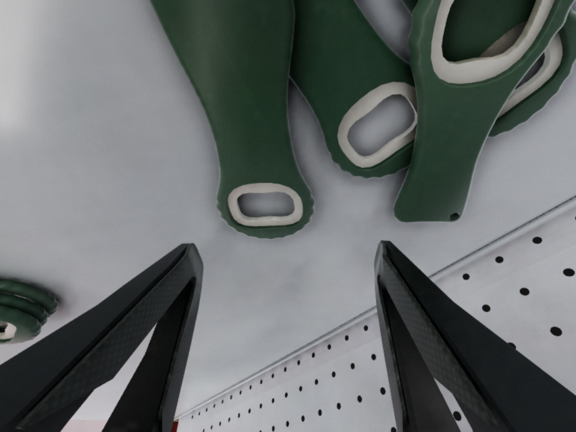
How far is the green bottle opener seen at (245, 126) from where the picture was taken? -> 89 millimeters
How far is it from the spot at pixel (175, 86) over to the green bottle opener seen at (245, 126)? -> 27 millimeters
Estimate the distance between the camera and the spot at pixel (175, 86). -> 90 millimeters
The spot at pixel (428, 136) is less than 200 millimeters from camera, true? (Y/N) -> Y
